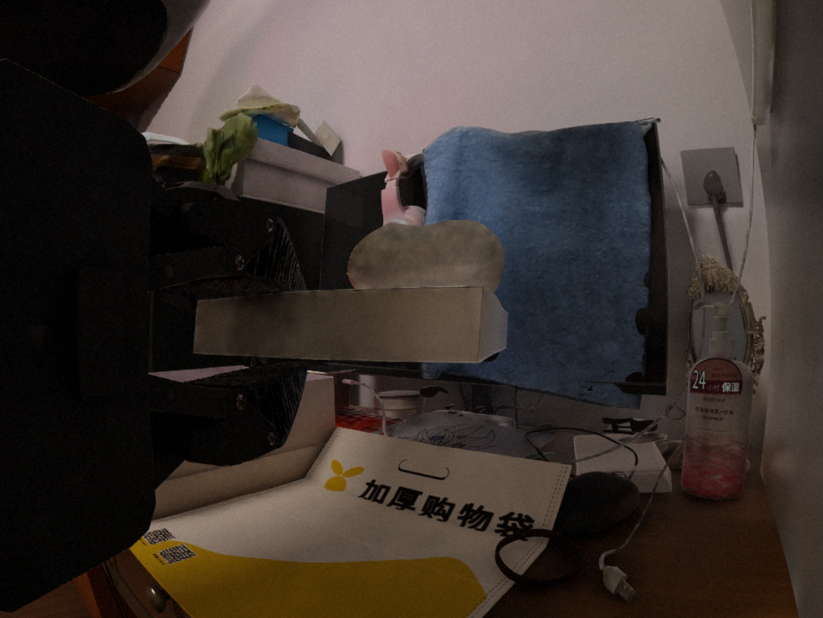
Input: Out of the white yellow shopping bag @ (347,549) and the blue towel @ (572,313), which one is the farther away?
A: the blue towel
B: the white yellow shopping bag
Output: A
Input: Can I get the width of the thick white book @ (463,336)?
A: 1.5 centimetres
B: 2.5 centimetres
C: 0.9 centimetres
D: 0.5 centimetres
Output: B
Input: Can you tell me whether the thick white book @ (463,336) or the black computer monitor @ (658,384) is closer to the camera?
A: the thick white book
B: the black computer monitor
Output: A
Input: In this image, which is closer: the dark grey mouse @ (595,508) or the white usb cable @ (617,584)?
A: the dark grey mouse
B: the white usb cable
Output: B
